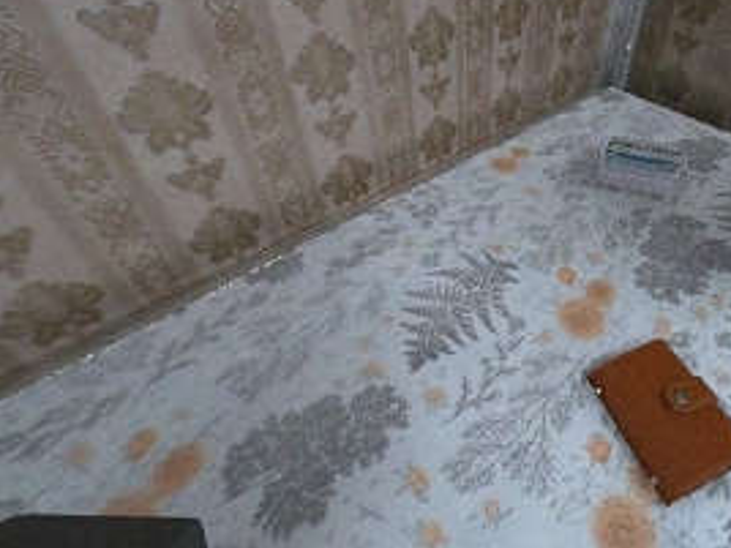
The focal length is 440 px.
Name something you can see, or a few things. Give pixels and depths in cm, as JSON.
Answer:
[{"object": "brown card holder", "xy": [636, 391], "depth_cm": 31.0}]

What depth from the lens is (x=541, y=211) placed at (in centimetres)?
49.3

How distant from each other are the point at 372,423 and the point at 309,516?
0.222 ft

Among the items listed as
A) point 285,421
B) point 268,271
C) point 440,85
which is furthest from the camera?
point 440,85

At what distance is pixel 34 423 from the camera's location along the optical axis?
431 millimetres

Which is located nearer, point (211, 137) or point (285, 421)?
point (285, 421)

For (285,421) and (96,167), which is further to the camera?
(96,167)

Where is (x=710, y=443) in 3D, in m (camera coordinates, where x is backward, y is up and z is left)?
(-0.271, -0.123, -0.246)

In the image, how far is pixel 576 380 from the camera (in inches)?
13.74

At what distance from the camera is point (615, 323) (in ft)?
1.230

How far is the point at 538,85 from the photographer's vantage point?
0.642 meters

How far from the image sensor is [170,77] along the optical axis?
40.3cm

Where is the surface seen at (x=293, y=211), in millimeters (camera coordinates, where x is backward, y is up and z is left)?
(-540, 75, 65)

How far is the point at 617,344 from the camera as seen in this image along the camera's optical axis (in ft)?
1.182

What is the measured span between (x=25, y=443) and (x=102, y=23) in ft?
0.994

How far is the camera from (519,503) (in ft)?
1.000

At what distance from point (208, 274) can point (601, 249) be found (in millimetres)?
418
